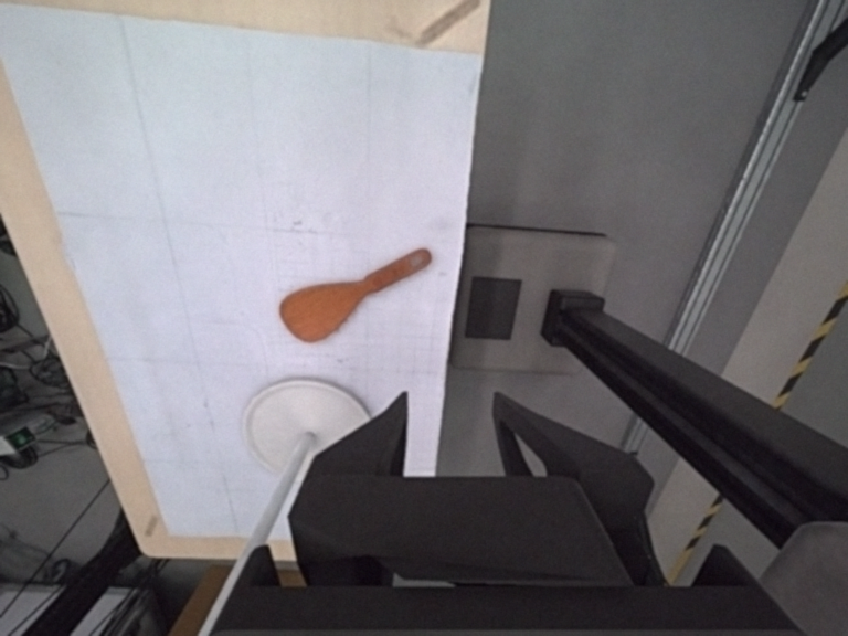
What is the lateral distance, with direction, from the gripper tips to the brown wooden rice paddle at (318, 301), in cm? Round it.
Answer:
Left: 16 centimetres
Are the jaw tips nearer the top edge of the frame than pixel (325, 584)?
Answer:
Yes
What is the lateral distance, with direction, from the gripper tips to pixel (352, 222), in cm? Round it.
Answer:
Left: 10 centimetres
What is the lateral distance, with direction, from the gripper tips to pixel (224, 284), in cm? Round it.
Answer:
Left: 28 centimetres
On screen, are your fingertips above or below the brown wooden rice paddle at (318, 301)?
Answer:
Below
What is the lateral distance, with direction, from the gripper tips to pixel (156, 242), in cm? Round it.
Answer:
Left: 35 centimetres
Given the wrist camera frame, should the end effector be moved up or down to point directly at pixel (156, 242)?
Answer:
Up
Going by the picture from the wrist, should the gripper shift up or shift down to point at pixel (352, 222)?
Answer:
Up
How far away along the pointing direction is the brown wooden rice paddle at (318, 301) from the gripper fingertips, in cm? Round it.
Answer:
25 centimetres
